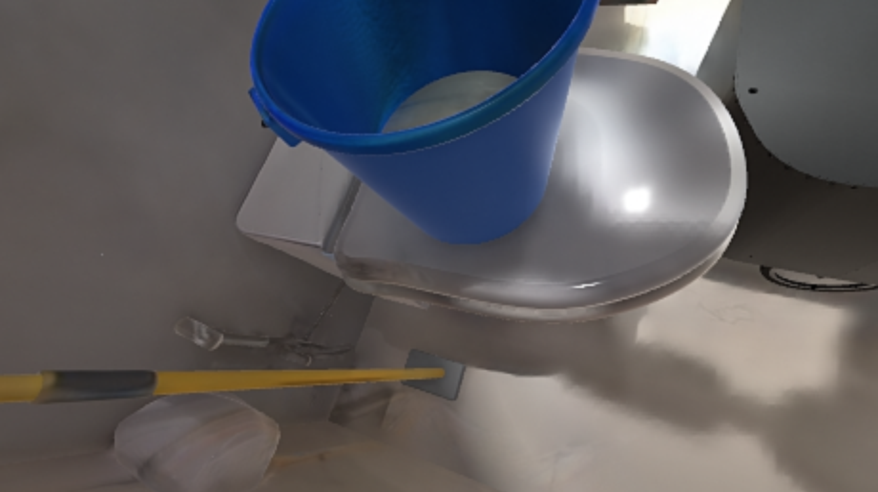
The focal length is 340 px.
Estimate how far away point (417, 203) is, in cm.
30.4
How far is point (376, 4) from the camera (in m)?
0.346
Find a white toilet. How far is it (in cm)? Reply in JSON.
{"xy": [291, 212], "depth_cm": 51.6}
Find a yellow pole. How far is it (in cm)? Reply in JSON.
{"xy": [16, 389], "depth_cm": 24.5}
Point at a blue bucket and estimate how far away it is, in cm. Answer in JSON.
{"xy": [436, 31], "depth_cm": 38.6}
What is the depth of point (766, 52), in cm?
52.2
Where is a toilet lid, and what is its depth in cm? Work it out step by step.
Position in the image: (609, 174)
Endpoints: (425, 289), (723, 104)
Size in pixels = √((723 - 425)² + (289 - 104)²) = 351 px
Physical size ≈ 44.4 cm
Depth = focal length × physical size / size in pixels = 340 × 44.4 / 351 = 43.0 cm
